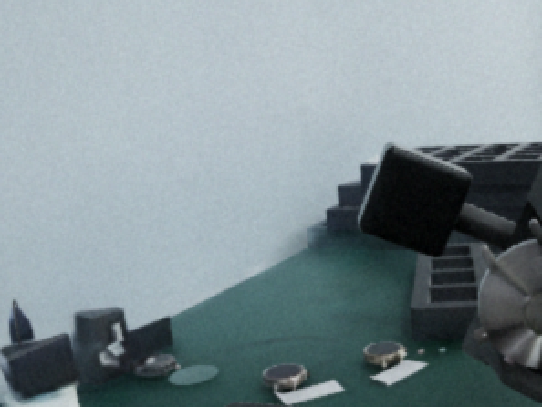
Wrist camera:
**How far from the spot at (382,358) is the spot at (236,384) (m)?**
0.138

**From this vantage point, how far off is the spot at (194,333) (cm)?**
81.0

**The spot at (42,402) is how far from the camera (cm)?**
57.9

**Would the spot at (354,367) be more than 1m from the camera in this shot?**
No.

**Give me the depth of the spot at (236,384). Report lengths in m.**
0.644

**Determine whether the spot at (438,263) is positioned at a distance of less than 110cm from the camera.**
Yes.

